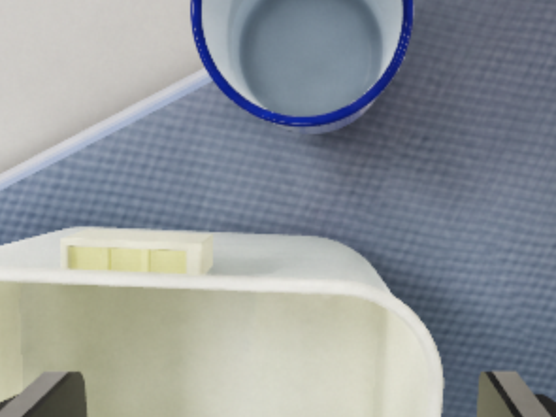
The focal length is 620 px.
measured distance pixel x=12, y=33 to the blue cup seen at x=281, y=27 (centimetres)	14
the blue cup seen at x=281, y=27 depth (centimetres)	29
camera-to-pixel x=404, y=8 distance (centimetres)	20
pixel x=490, y=72–pixel x=55, y=100 distance (centimetres)	22
distance camera to pixel x=490, y=72 (centimetres)	29
